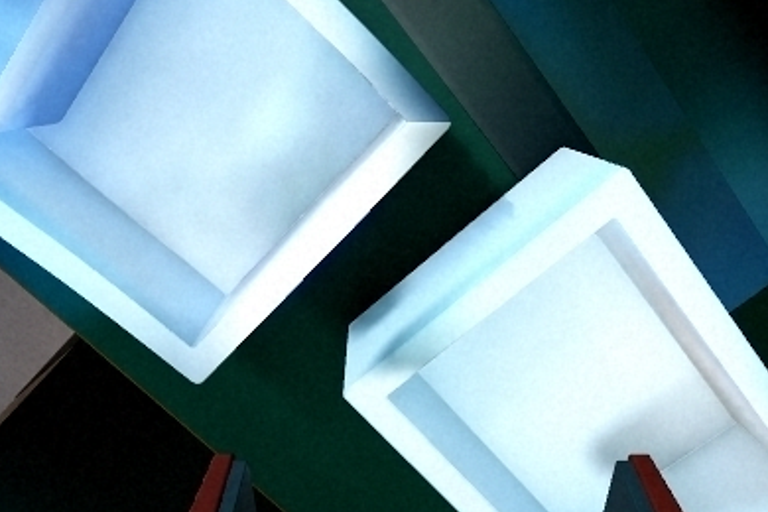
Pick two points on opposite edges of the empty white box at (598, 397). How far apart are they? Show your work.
Real size ≈ 18.8 cm
Opposite edges: (449, 501), (726, 309)
Apparent size = √((726 − 449)² + (501 − 309)²) = 337 px
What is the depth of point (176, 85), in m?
0.384
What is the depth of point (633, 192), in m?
0.324
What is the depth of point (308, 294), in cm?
45.5
